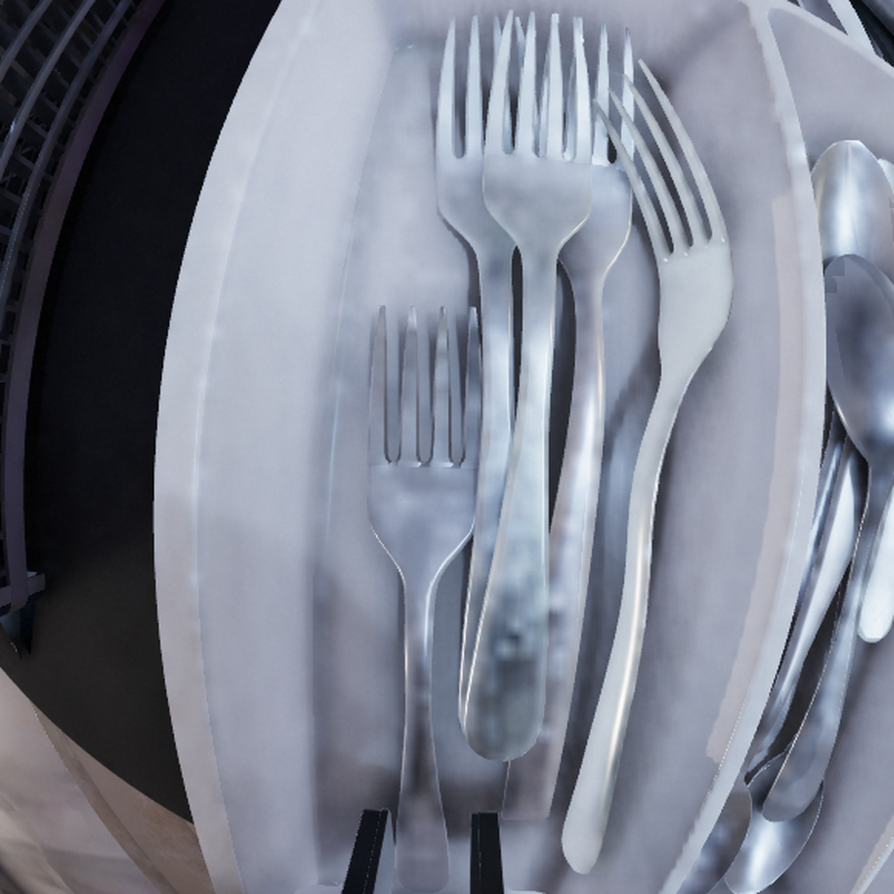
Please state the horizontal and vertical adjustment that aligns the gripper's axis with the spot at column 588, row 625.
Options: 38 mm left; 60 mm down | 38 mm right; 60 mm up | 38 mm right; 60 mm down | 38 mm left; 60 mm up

38 mm right; 60 mm up

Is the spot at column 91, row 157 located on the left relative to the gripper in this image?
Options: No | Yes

Yes

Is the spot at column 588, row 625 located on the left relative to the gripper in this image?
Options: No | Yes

No

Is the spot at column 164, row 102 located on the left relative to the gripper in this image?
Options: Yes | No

Yes

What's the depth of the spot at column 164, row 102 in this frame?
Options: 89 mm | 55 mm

89 mm

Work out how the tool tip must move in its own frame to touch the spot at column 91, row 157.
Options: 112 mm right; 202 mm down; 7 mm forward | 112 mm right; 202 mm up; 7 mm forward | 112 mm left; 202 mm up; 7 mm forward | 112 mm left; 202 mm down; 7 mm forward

112 mm left; 202 mm up; 7 mm forward

